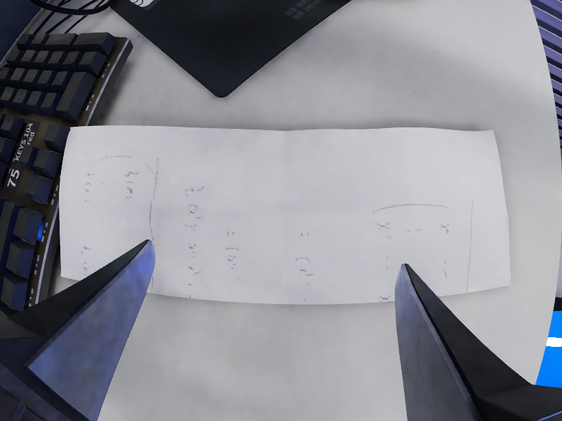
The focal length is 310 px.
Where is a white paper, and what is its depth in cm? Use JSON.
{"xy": [336, 219], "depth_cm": 18.0}
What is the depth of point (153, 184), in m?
0.17
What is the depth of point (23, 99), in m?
0.17
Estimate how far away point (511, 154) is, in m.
0.20
